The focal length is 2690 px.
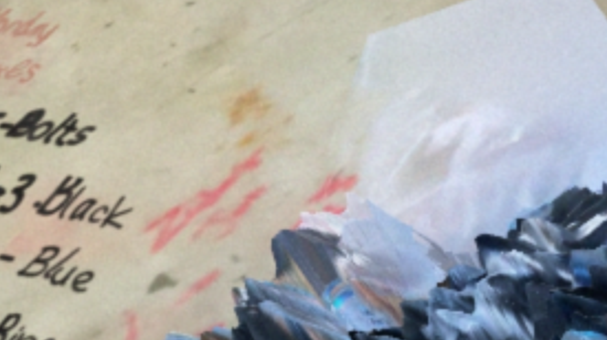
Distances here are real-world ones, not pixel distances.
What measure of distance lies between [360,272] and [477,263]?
41 mm

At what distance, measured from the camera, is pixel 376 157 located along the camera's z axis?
39.84 inches

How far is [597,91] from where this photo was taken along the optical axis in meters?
0.963

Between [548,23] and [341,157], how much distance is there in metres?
0.094

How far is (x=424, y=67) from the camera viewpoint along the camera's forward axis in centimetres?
104.4

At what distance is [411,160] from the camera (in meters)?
0.995

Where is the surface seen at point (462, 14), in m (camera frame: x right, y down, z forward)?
(0.062, -0.061, 1.056)

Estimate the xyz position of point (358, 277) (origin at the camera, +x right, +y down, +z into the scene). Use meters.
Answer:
(0.019, 0.036, 0.912)

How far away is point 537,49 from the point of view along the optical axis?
100.6cm

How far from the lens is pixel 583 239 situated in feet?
2.773

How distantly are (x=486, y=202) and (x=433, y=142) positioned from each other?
0.053m

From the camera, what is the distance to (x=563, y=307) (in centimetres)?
79.6

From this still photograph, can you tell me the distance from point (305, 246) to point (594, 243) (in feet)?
0.404

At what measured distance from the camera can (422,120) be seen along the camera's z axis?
1.014 m

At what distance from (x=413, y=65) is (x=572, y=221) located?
199 millimetres

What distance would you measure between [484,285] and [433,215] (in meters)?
0.136

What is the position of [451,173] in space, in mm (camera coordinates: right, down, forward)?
(53, 1, 973)

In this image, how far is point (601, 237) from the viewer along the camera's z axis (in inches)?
33.08
